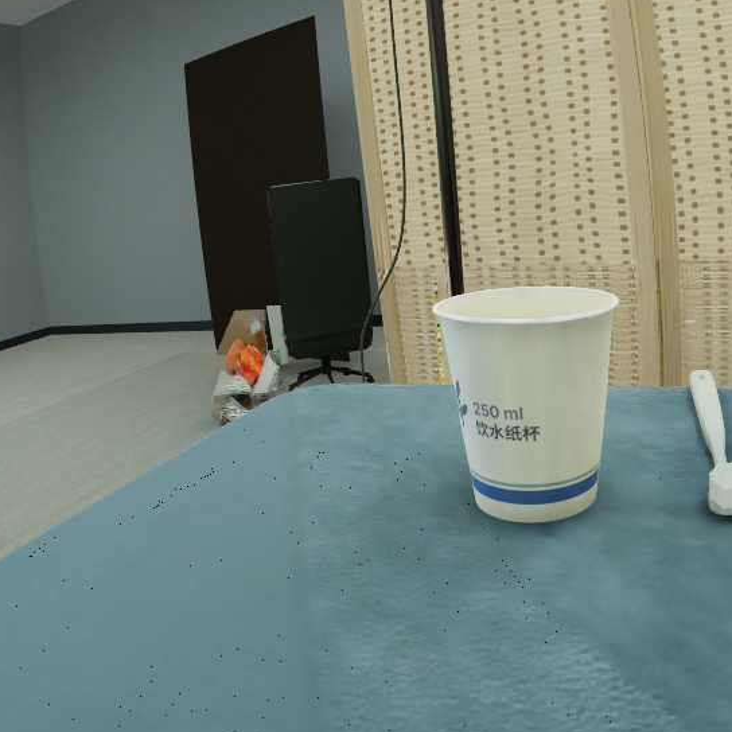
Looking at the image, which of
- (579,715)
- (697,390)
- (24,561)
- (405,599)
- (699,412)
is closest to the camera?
(579,715)

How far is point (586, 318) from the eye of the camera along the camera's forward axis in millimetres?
225

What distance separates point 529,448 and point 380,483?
91 millimetres

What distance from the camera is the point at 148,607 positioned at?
0.739 ft

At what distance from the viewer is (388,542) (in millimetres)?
258

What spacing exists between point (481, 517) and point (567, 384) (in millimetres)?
70

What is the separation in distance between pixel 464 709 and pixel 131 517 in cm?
19.6

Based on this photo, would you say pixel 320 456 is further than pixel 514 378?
Yes

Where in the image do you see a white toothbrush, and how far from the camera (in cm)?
(723, 485), 22.9 cm

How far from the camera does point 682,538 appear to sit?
22.4 cm

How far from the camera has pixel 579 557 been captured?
0.742 feet

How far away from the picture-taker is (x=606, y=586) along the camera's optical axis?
20.6cm

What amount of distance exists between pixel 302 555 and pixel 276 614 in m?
0.04

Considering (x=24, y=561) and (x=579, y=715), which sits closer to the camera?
(x=579, y=715)

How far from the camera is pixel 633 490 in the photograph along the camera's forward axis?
269mm

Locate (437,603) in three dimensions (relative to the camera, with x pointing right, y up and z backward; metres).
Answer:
(0.023, -0.079, -0.213)

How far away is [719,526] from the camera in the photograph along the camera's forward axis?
22.6 cm

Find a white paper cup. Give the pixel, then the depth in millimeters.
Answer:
[557, 339], 228 millimeters

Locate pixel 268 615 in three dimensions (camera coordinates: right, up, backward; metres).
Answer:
(-0.034, -0.084, -0.216)
